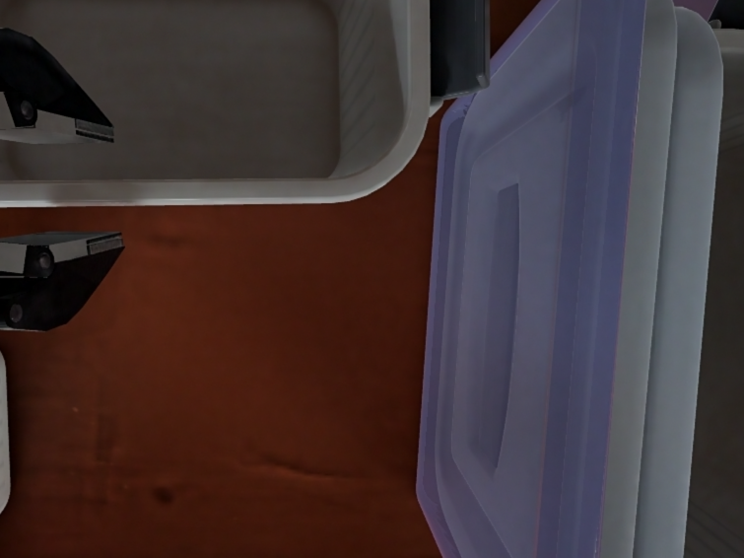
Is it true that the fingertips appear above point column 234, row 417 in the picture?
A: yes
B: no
A: yes
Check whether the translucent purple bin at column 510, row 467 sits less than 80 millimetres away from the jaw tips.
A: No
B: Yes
A: No
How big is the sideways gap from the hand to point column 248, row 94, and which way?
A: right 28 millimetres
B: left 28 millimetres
A: right 28 millimetres
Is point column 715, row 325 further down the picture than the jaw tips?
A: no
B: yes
B: yes
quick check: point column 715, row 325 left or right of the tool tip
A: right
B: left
A: right
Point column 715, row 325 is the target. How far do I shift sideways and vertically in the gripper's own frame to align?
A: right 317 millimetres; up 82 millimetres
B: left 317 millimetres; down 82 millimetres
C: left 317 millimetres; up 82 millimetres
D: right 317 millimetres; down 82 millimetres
D: right 317 millimetres; down 82 millimetres
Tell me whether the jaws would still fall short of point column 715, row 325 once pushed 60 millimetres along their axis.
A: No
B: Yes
B: Yes
